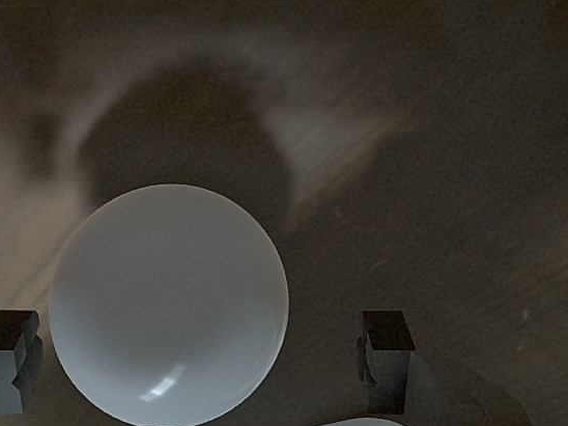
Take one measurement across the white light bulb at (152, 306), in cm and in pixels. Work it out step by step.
Physical size ≈ 5.5 cm
Edges: (48, 306), (287, 306)
Size in the image = 287 - 48 = 239 px
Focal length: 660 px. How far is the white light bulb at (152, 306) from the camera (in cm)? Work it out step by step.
Distance from the camera = focal length × physical size / size in the image = 660 × 5.5 / 239 = 15.2 cm
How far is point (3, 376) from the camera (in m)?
0.146
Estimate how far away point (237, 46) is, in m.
0.152
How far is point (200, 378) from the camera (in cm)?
14.2
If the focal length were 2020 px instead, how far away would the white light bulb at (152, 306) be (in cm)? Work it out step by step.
Distance from the camera = focal length × physical size / size in the image = 2020 × 5.5 / 239 = 46.5 cm
